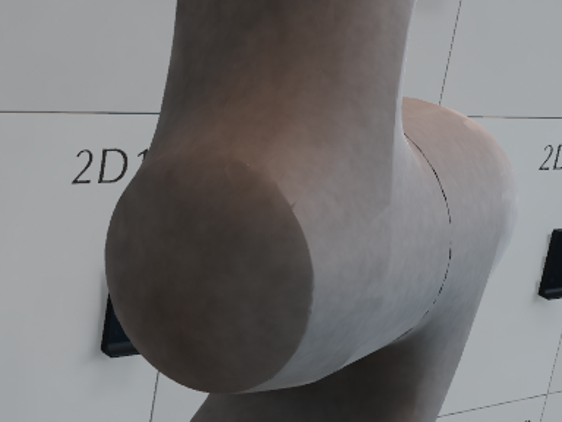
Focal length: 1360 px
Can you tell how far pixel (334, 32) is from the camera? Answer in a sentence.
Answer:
I'd say 53 centimeters.
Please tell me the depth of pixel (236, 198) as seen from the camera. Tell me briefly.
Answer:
Estimated at 49 centimeters.
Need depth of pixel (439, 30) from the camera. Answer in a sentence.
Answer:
It's about 168 centimeters away.
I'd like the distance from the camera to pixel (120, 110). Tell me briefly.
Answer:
Approximately 140 centimeters.
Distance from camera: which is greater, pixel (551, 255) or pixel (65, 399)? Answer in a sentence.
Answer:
Pixel (551, 255) lies farther out.
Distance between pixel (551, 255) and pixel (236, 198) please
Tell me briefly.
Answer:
Approximately 153 centimeters.
